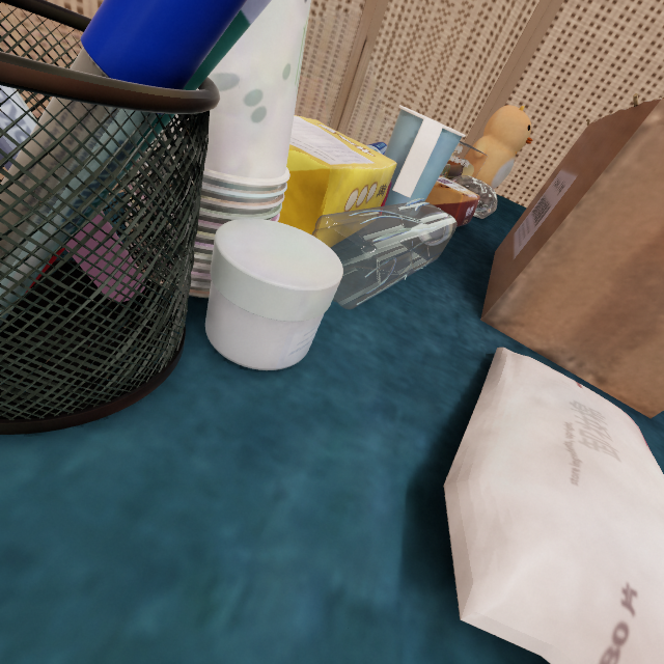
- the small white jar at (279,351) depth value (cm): 13.6
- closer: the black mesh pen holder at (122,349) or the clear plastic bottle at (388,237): black mesh pen holder
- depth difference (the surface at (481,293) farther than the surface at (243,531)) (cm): 21.2
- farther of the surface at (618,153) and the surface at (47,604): surface at (618,153)
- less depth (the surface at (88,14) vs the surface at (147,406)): surface at (147,406)
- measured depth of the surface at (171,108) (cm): 6.5
